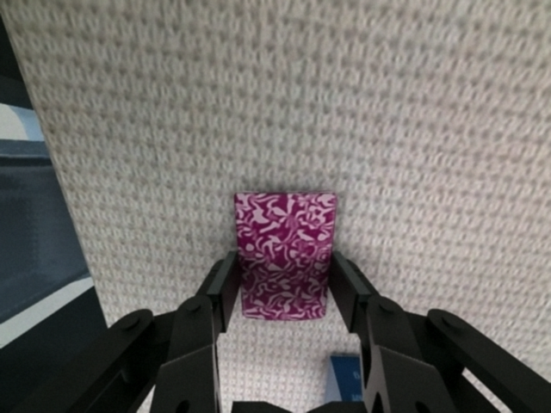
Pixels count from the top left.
The pink packet at (277, 231) has a depth from the camera of 0.090 m.
Between the point at (331, 79) and the point at (287, 365), the more distant from the lens is the point at (287, 365).
Judging by eye, the point at (405, 411) is 0.032 m from the camera.
